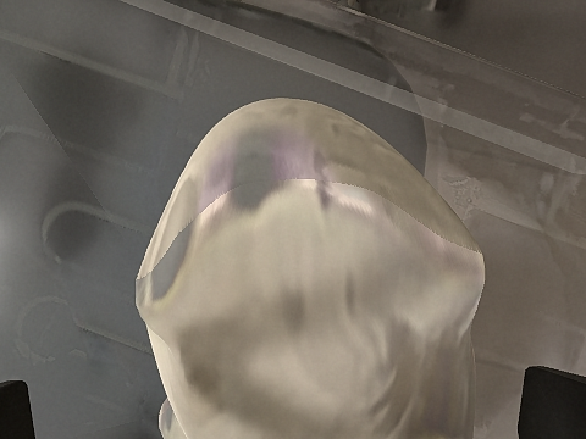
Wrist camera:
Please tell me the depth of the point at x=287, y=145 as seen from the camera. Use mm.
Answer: 113 mm.
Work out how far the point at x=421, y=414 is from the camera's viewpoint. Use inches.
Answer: 4.1 in.
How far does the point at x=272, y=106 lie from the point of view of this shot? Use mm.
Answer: 130 mm.
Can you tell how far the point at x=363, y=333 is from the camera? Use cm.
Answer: 9.5 cm.
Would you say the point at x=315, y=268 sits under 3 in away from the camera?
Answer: No.
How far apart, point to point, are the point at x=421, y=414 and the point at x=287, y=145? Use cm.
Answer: 7.7 cm.
